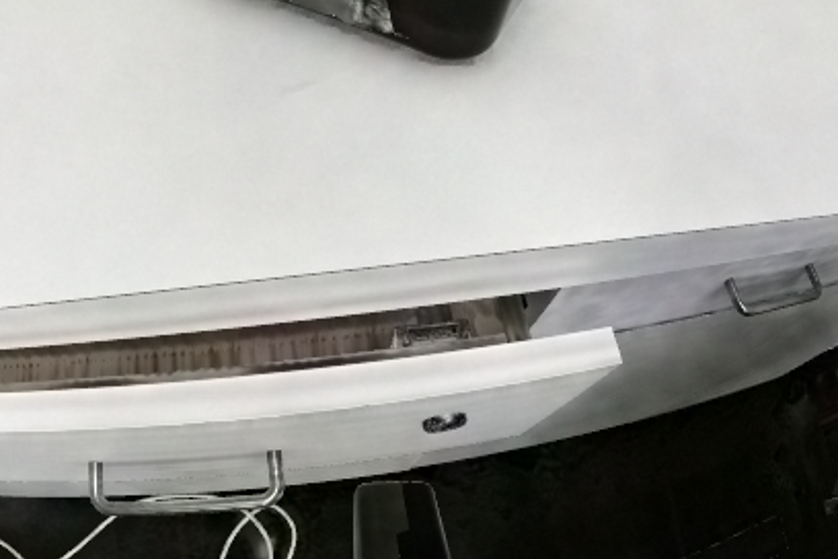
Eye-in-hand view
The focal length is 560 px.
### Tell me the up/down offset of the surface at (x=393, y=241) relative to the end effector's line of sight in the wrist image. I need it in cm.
2.9 cm up relative to the gripper axis.

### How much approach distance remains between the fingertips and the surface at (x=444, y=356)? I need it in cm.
Estimated 13.8 cm.

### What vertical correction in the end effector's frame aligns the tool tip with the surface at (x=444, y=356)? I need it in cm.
It's 2.3 cm down in the gripper's frame.

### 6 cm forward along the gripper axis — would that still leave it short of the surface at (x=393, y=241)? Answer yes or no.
Yes

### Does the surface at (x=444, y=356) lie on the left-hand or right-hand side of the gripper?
Right!

